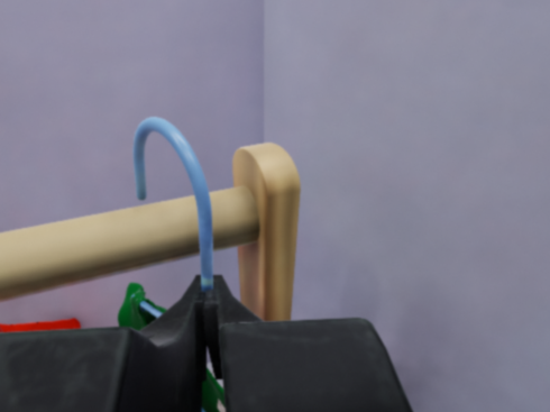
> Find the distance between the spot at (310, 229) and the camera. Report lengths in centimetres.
48.4cm
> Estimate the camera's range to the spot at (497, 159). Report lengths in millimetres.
277mm
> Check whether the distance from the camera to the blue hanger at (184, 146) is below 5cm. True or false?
false
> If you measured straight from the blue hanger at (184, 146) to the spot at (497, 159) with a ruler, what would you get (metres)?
0.273m
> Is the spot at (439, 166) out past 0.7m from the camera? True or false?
false
